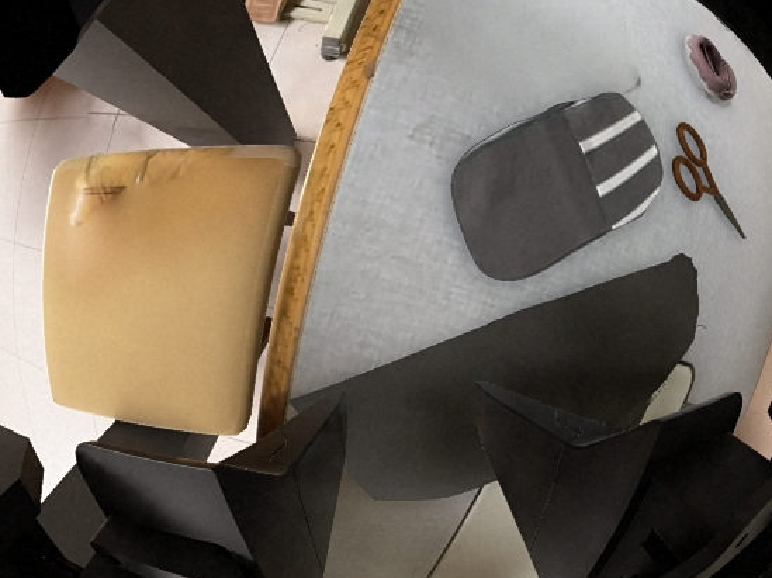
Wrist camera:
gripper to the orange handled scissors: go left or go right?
right
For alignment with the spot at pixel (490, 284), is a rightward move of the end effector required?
yes
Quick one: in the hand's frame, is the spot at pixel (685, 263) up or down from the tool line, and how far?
0.045 m up
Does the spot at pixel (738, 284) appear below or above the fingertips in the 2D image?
above
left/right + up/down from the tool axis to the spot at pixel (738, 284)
0.324 m right and 0.030 m up
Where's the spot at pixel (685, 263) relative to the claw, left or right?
right
